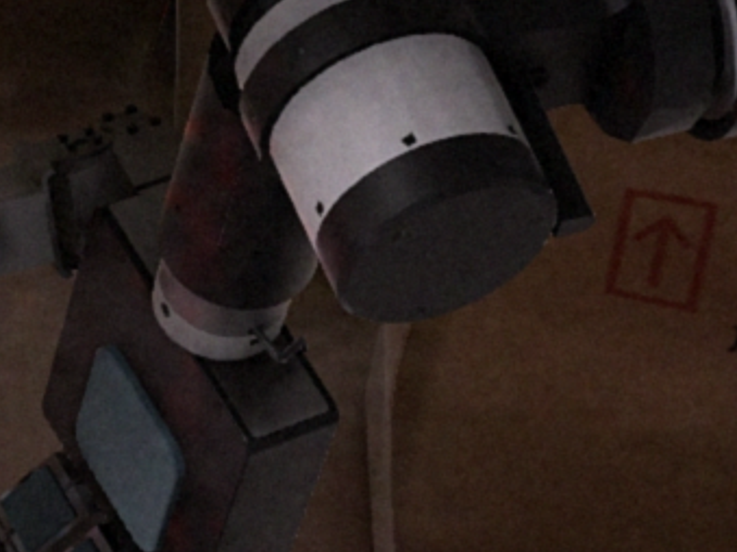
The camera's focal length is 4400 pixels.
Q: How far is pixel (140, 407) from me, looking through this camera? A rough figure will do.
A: 1.4 meters
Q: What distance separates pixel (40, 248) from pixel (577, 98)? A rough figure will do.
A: 0.2 meters
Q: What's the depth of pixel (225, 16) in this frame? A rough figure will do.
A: 1.2 meters
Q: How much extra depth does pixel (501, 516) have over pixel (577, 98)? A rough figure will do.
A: 0.9 meters
